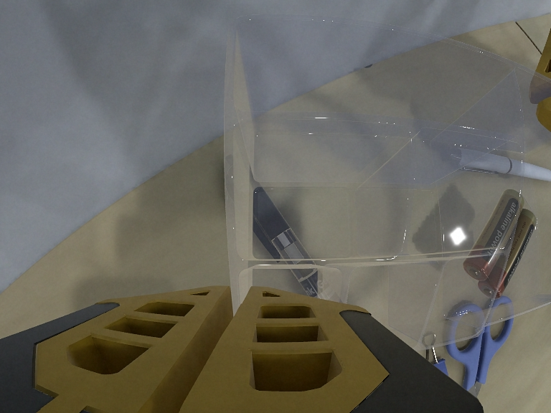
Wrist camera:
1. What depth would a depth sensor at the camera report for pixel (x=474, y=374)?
4.7 inches
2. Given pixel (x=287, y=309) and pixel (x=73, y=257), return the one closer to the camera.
Pixel (x=287, y=309)
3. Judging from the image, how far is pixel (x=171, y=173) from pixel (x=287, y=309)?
4.7 inches
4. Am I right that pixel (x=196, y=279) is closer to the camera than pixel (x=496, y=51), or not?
Yes
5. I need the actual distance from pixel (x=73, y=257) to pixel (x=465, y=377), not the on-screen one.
10.5 inches
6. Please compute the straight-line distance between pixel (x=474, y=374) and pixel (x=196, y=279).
7.4 inches
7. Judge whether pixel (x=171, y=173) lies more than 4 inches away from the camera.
Yes
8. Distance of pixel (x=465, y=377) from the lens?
4.8 inches
